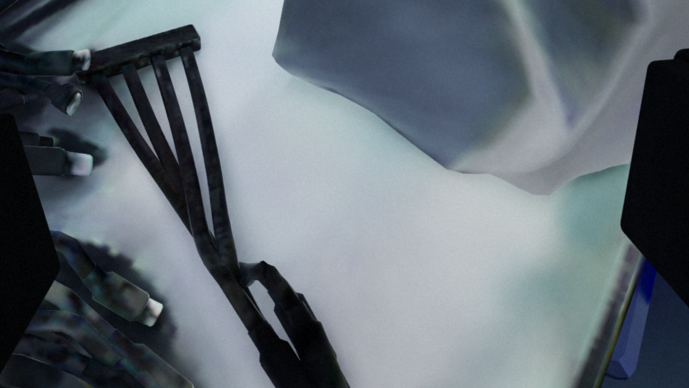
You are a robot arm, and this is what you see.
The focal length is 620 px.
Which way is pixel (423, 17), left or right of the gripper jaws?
right
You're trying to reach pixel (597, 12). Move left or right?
From what I can see, right.
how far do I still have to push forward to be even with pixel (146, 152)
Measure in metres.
About 0.14 metres, forward only.
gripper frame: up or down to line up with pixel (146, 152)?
The gripper should go down.
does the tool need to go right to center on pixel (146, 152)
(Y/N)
N
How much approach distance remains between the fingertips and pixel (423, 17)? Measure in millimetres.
About 106 millimetres along the axis.
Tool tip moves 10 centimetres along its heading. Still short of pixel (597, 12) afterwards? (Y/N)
N
